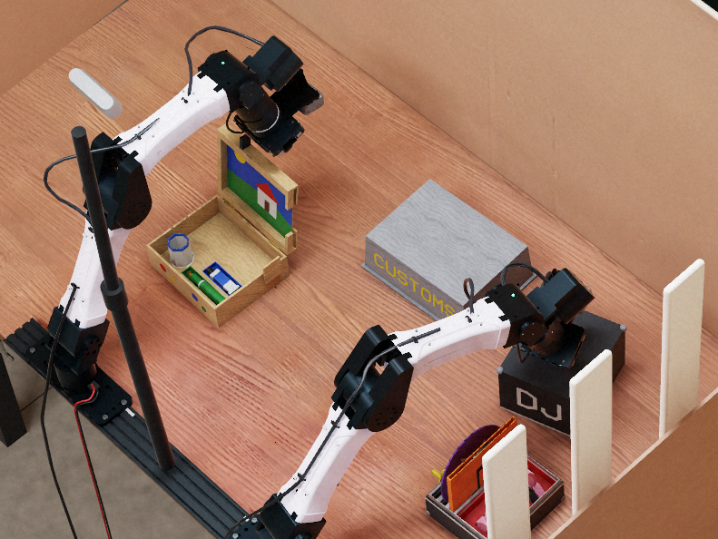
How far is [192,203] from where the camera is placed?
443.9 centimetres

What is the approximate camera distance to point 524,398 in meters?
4.09

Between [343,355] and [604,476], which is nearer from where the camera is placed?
[604,476]

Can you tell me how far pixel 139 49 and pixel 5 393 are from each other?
73.9 centimetres

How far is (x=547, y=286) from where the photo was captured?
12.694 feet

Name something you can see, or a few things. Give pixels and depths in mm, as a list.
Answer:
- paint box [237, 248]: 4360 mm

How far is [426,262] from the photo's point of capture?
422.3cm

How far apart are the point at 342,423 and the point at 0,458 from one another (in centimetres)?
143.9

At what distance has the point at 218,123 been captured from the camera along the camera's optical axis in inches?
178.66

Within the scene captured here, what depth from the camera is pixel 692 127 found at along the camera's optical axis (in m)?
3.85

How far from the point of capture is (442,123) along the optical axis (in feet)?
14.69

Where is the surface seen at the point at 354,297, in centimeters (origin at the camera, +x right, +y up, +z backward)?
(-0.7, -4.5, -429.8)

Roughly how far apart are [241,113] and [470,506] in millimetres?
702

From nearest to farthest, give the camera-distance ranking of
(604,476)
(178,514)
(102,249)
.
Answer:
(604,476) → (102,249) → (178,514)

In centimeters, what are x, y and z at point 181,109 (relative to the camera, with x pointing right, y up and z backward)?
(-26.7, 24.2, -397.1)

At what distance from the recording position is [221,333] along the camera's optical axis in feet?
14.03

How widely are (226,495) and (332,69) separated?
2.905 ft

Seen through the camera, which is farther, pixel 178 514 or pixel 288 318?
pixel 178 514
